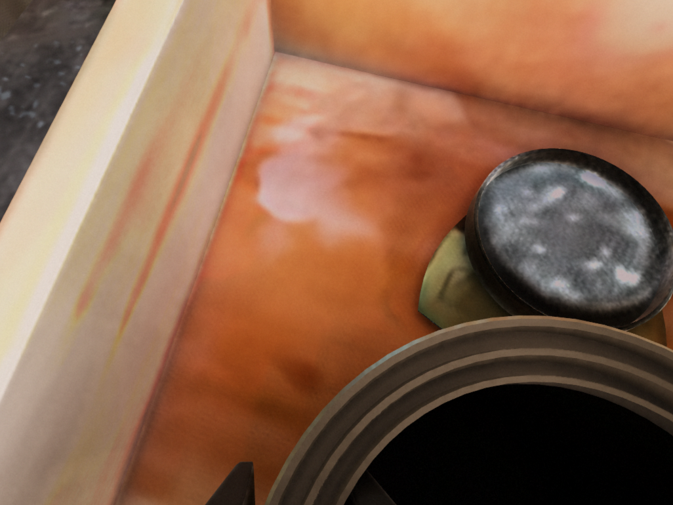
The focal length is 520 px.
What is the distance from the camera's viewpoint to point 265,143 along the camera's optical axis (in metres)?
0.271

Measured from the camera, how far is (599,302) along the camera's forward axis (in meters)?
0.241

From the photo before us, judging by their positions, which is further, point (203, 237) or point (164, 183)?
point (203, 237)

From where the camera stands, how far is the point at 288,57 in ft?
0.949

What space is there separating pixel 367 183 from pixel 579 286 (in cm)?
11.0

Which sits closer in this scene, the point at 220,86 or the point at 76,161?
the point at 76,161

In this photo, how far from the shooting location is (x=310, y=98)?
0.924 ft

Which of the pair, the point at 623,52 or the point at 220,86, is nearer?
the point at 220,86

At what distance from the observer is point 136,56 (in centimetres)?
14.4

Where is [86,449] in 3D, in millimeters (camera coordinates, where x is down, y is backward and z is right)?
(64, -167, -82)

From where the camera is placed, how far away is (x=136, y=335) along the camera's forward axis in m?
0.186

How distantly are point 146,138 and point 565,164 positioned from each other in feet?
0.691

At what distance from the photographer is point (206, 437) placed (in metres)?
0.222

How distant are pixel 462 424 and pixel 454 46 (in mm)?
177

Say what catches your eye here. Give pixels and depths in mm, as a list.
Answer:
- small round lid (580, 248): 251 mm

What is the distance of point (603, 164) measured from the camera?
0.855 ft

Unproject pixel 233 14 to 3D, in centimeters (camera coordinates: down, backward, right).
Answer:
(-9.6, -20.2, -4.1)

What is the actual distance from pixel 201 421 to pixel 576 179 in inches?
8.46
